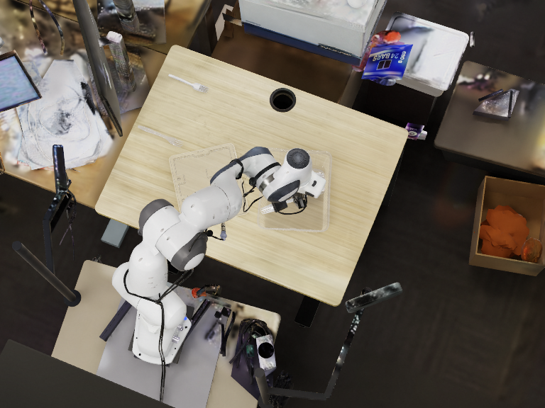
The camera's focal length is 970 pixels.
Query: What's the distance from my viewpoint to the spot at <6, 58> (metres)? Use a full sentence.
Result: The spot at <6, 58> has a depth from the camera of 3.11 meters.
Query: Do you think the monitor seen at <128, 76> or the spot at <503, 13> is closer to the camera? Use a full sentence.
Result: In this photo, of the monitor seen at <128, 76> and the spot at <503, 13>, the one closer to the camera is the monitor seen at <128, 76>.
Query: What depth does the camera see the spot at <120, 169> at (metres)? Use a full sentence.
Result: The spot at <120, 169> has a depth from the camera of 3.35 meters.
